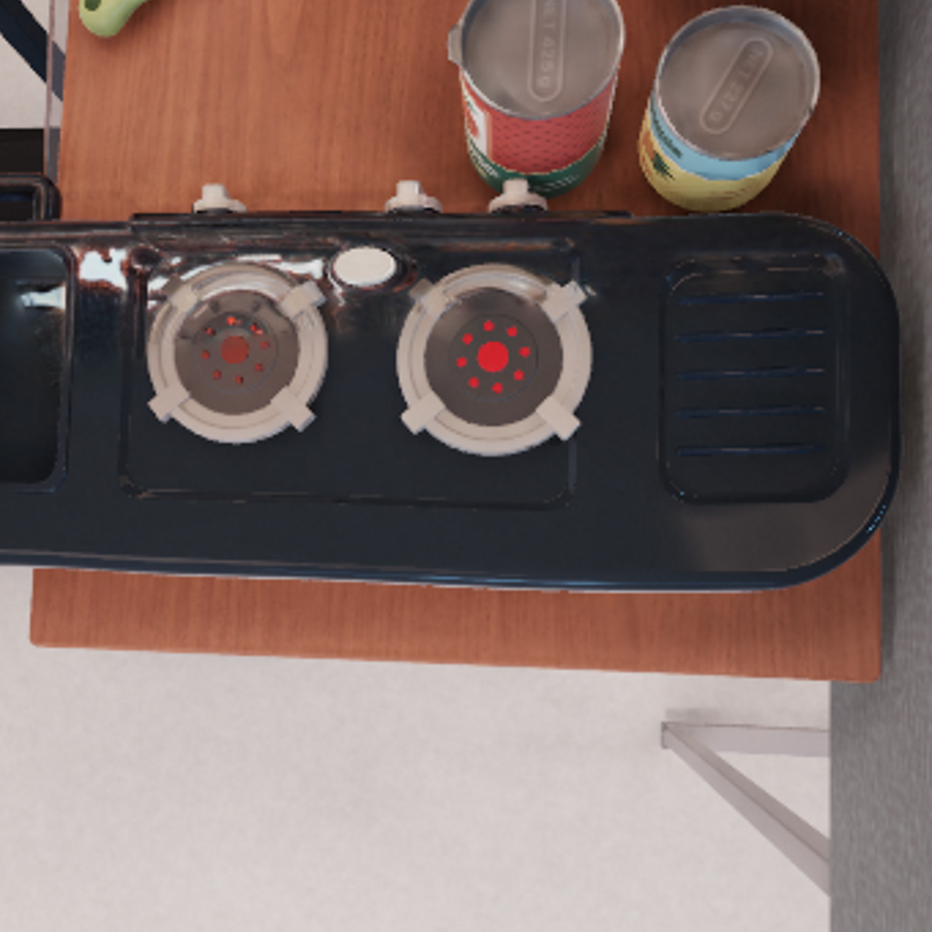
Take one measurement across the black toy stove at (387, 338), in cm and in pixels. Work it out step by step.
Physical size ≈ 17.3 cm
Endpoints: (380, 581), (392, 197)
Size in the image = √((392 − 380)² + (581 − 197)²) = 384 px
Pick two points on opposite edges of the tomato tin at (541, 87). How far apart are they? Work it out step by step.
Physical size ≈ 6.0 cm
Endpoints: (462, 87), (614, 87)
Size in the image = 614 − 462 = 152 px
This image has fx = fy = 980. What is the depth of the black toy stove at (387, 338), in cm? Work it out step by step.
Depth = focal length × physical size / size in the image = 980 × 17.3 / 384 = 44.2 cm
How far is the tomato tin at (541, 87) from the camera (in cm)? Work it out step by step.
Depth = focal length × physical size / size in the image = 980 × 6.0 / 152 = 38.7 cm
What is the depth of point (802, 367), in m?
0.40
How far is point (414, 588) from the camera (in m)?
0.46
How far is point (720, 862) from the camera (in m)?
1.11
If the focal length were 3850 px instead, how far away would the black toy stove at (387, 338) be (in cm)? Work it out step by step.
Depth = focal length × physical size / size in the image = 3850 × 17.3 / 384 = 173.5 cm
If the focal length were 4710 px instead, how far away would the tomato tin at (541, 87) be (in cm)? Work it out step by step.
Depth = focal length × physical size / size in the image = 4710 × 6.0 / 152 = 185.9 cm
